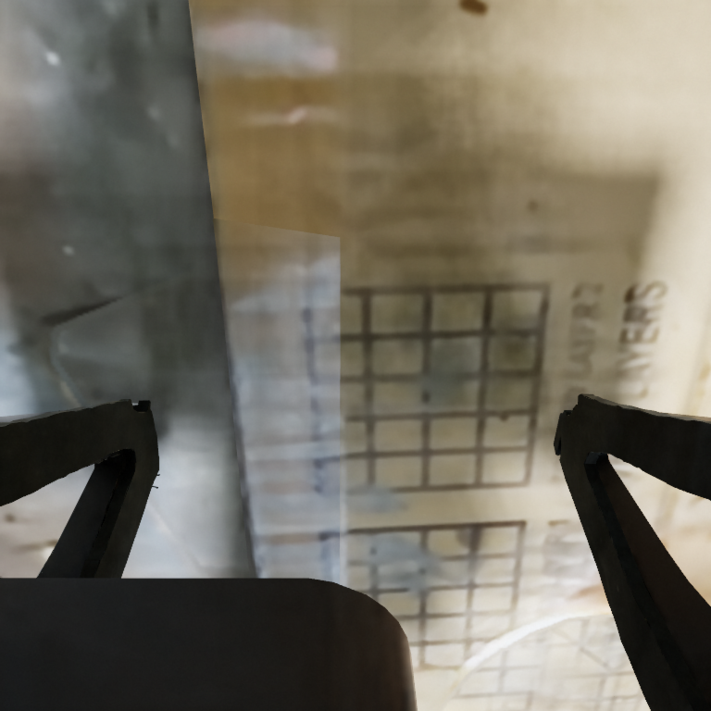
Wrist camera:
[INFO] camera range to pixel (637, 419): 77 millimeters
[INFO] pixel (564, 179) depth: 98 millimeters
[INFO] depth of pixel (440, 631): 137 millimeters
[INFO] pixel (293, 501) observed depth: 120 millimeters
